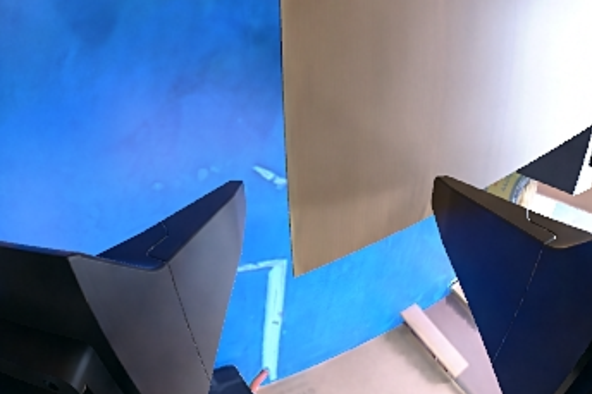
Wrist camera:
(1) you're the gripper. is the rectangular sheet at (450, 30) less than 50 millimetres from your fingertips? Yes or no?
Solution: No.
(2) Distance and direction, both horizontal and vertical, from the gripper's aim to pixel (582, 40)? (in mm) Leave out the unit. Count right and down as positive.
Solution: (+160, -49)
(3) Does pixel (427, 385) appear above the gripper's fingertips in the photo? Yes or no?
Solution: No.
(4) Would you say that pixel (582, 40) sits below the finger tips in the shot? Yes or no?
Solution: No.
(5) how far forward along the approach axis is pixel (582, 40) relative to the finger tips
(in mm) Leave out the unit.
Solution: 89
